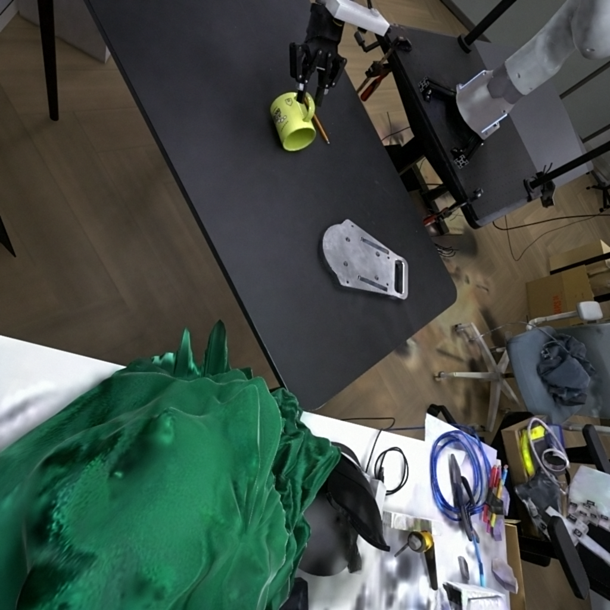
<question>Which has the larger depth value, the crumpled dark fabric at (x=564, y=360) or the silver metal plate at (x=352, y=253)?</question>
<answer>the crumpled dark fabric</answer>
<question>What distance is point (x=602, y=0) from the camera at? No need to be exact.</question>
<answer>approximately 29 in</answer>
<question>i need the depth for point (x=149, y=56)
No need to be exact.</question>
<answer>approximately 29 in</answer>
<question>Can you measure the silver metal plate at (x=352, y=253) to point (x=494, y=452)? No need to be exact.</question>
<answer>approximately 28 in</answer>
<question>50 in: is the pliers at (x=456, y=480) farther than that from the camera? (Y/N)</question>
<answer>N</answer>
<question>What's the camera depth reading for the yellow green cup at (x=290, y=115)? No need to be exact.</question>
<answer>approximately 31 in</answer>
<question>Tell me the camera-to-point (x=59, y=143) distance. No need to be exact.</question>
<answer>approximately 51 in</answer>
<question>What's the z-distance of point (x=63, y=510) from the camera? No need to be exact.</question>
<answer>approximately 14 in</answer>
